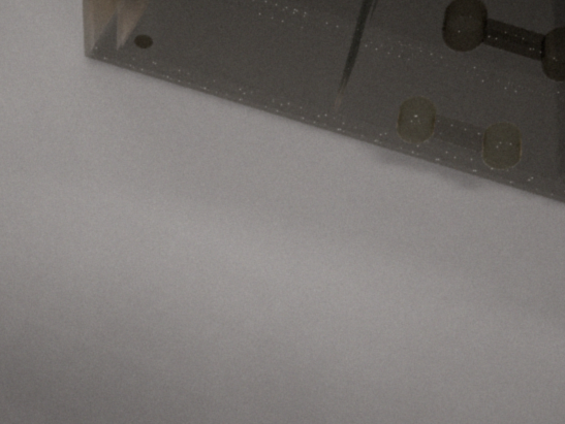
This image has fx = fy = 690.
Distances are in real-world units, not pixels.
Prompt: What is the Euclidean distance between point <145, 199> and point <548, 422>?
Response: 12.0 centimeters.

Prompt: What's the spatial distance between point <385, 326> and point <175, 245>?
Response: 6.0 centimeters.

Prompt: distance camera point <421, 186>
Response: 21.5 centimeters.

Prompt: Which is at a greater distance from the camera, point <282, 155> or point <385, 326>?
Response: Point <282, 155>.

